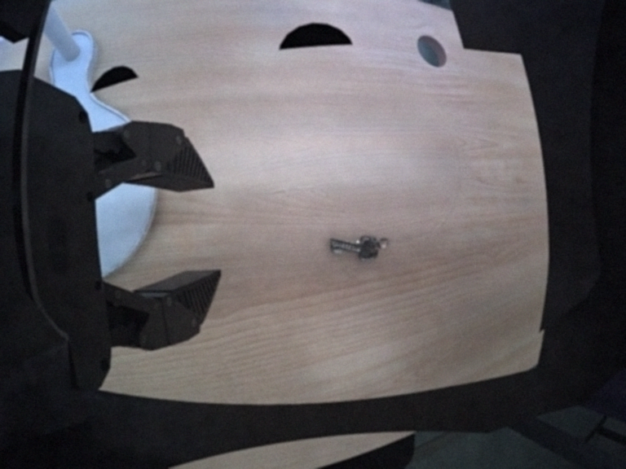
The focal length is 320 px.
distance camera the surface at [556, 214]
Measure in millimetres. Tell me briefly.
Answer: Around 15mm.
what is distance between the surface at [146, 176] and the surface at [180, 330]
Measure in millimetres. Tell me briefly.
Answer: approx 77mm
In this picture, how far from the camera is the surface at [146, 176] in millimetres? Tell me briefly.
Answer: It's 137mm away.
How far is the surface at [148, 340] to the surface at [79, 293] in millimetres? Tell me briefly.
Answer: My estimate is 59mm.
camera to the surface at [79, 293] distance pls
Measure in millimetres. Tell me briefly.
Answer: Close to 66mm.
Can you tell if the surface at [180, 330] is closer to the camera than the surface at [139, 327]?
Answer: No
Can you tell how far the surface at [202, 300] is from the camera in millimetres? Tell me briefly.
Answer: That's 173mm.
camera to the surface at [148, 340] distance pls
Measure in millimetres. Tell me briefly.
Answer: Somewhere near 116mm.
